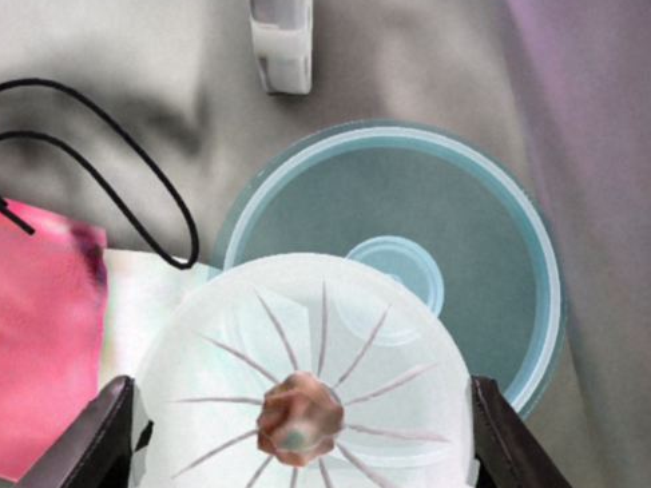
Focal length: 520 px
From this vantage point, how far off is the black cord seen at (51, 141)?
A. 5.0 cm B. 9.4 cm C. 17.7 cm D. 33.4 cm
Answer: C. 17.7 cm
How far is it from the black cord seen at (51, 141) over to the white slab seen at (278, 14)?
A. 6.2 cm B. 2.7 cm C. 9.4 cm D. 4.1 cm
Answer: C. 9.4 cm
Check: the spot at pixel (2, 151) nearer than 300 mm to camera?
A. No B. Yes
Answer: B. Yes
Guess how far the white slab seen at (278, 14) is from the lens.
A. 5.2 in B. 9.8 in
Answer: A. 5.2 in
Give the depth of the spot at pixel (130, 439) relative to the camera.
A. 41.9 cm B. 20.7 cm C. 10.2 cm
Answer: C. 10.2 cm
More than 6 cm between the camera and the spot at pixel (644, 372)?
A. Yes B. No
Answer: A. Yes
